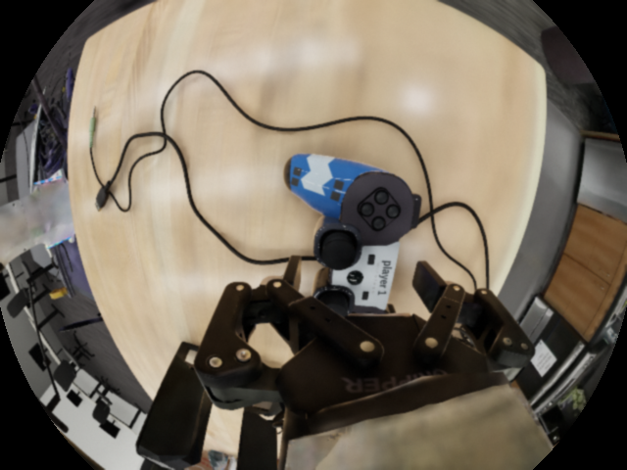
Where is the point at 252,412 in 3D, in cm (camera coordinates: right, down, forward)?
(-9.0, 26.0, 24.2)

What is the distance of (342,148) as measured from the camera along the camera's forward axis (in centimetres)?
15.3

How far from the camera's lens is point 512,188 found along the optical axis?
0.15 metres

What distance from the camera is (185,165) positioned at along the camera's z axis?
0.16 m

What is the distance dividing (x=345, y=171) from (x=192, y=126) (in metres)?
0.14

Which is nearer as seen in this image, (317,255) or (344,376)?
(344,376)

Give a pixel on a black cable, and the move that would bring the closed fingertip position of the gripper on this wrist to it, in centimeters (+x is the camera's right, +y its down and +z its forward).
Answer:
(211,228), offset (-12.2, -2.6, 1.1)

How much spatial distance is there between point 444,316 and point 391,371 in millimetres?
36

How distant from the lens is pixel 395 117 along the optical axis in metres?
0.14

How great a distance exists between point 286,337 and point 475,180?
7.41 inches

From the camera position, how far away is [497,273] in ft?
0.59

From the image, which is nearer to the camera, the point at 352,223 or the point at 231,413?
the point at 352,223

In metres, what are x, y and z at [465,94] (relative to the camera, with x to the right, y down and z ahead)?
(0.126, -0.117, 0.127)

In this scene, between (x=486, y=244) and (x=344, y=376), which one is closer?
(x=344, y=376)

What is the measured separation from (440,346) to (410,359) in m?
0.01

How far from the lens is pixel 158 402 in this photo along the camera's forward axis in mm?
146

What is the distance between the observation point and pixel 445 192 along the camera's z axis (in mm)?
158

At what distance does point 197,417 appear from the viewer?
15.5 cm
